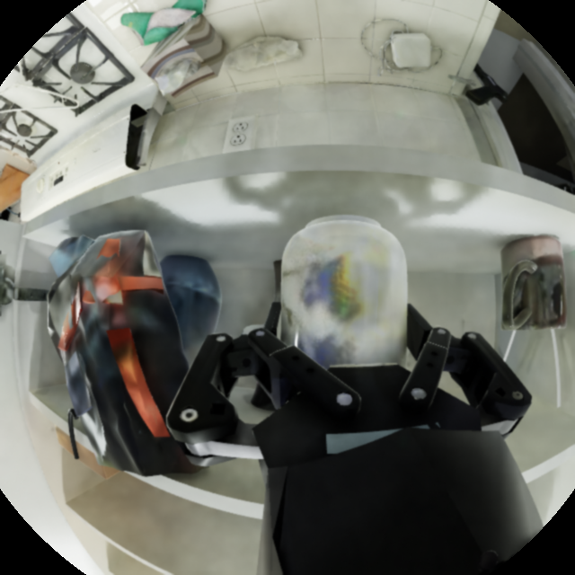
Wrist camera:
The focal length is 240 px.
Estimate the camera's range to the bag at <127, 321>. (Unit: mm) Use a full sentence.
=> Along the camera's viewing axis, the bag at <127, 321> is 123 mm out.
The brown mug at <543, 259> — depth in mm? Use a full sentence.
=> The camera depth at the brown mug at <543, 259> is 132 mm.
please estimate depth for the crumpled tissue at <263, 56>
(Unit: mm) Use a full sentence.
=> From where the picture was taken, the crumpled tissue at <263, 56> is about 344 mm away.
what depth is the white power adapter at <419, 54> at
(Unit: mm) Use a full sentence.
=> The white power adapter at <419, 54> has a depth from the camera of 276 mm.
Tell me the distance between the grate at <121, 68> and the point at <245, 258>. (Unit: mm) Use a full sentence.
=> A string stretched from the grate at <121, 68> to the point at <245, 258> would measure 604 mm.
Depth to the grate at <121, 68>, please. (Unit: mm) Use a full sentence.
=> Measured from the camera, the grate at <121, 68> is 313 mm away.
